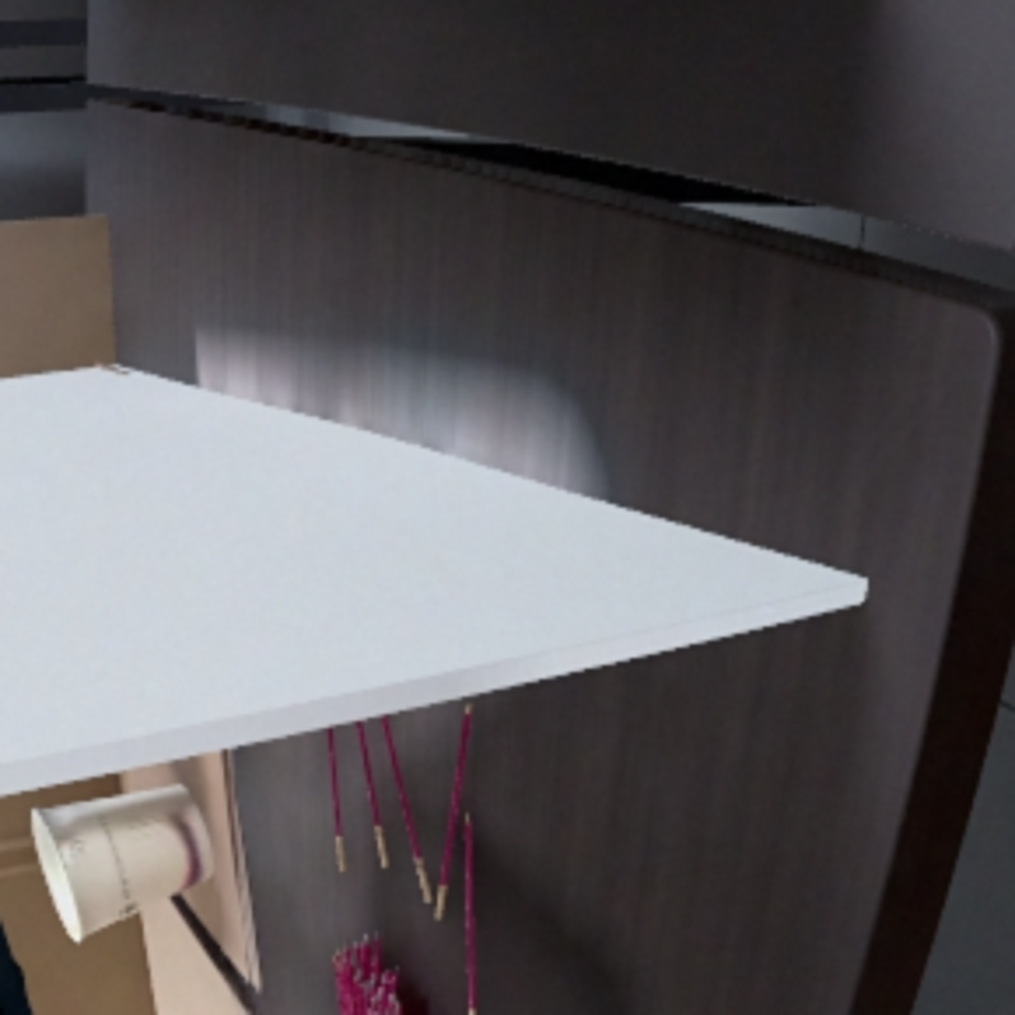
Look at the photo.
The span of the white paper cup seen at (106, 862) from edge to edge is 6.1 cm.
